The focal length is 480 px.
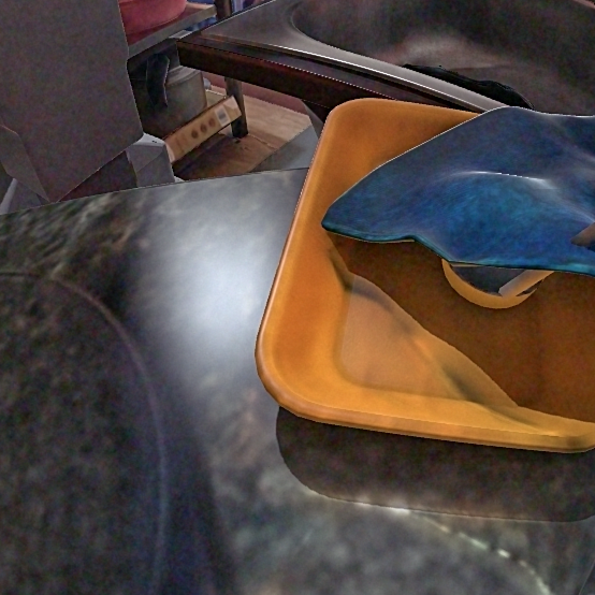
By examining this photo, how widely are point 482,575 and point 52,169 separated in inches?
23.18

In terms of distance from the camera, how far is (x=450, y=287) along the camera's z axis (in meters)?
0.191

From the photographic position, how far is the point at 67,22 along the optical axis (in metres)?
0.435

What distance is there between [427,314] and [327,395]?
59 millimetres

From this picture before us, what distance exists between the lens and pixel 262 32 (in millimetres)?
333

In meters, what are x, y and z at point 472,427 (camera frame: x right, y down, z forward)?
(0.051, 0.038, 0.131)

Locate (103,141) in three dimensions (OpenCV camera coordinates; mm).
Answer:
(-253, -203, 572)

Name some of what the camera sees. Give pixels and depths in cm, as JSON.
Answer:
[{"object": "pink basin", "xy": [144, 4], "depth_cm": 98.1}]

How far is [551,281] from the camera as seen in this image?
0.596ft

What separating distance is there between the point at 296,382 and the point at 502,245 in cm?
8.4

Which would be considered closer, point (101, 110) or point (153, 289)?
point (153, 289)

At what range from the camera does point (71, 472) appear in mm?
152

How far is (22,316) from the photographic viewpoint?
19.5 centimetres

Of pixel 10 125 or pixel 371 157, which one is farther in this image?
pixel 10 125

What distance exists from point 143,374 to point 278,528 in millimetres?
77

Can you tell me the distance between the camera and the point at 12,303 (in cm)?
20.0

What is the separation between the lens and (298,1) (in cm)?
38.4

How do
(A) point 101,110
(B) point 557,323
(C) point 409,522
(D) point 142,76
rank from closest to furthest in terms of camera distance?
(C) point 409,522 → (B) point 557,323 → (A) point 101,110 → (D) point 142,76
